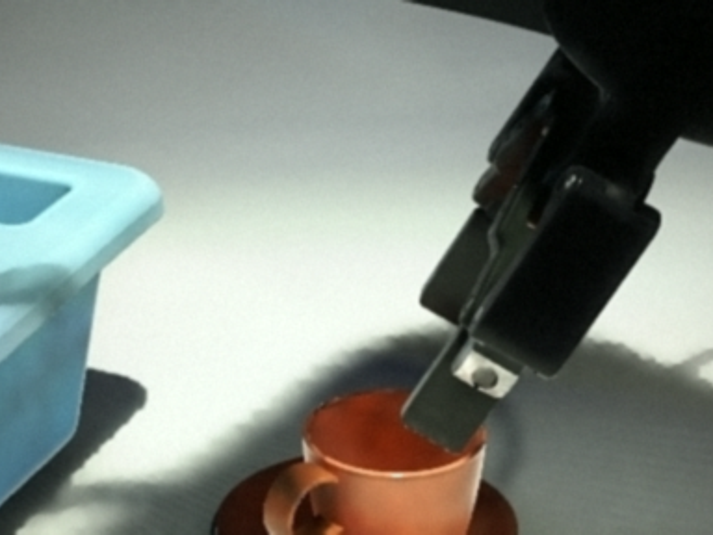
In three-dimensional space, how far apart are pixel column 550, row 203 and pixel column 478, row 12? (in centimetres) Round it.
98cm
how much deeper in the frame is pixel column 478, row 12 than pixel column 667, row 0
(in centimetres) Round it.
98cm
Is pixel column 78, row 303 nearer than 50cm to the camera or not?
no
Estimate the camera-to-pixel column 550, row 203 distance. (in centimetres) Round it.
77cm
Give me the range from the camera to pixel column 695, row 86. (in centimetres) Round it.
78cm
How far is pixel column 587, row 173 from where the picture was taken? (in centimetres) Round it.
76cm
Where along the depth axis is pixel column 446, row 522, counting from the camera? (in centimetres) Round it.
86cm
